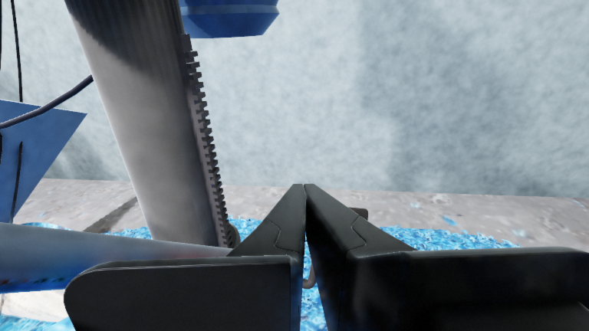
How far is point <179, 158> from my fingertips?
[A] 0.384 metres
[B] 0.217 metres
[C] 0.679 metres
[D] 1.201 metres
-> [B] 0.217 metres
How far laterally do the gripper fingers have to travel to be aligned with point <92, 57>?
[A] right 0.170 metres
[B] left 0.170 metres
-> [B] left 0.170 metres
How far does point <132, 113> sit to either side of the jaws?
[A] right 0.146 metres
[B] left 0.146 metres
-> [B] left 0.146 metres
Is the gripper going to be short of point <92, 57> even after moving 0.4 metres in the direction it points?
[A] Yes
[B] No
-> [B] No
How far do you have to raise or lower the gripper, in its own frame, to point straight at point <92, 57>?
[A] up 0.047 metres
[B] down 0.047 metres
-> [A] up 0.047 metres
Question for the scene: gripper goes 0.3 metres ahead in its facing direction — is point <132, 113> still beyond it?
[A] No
[B] Yes
-> [A] No
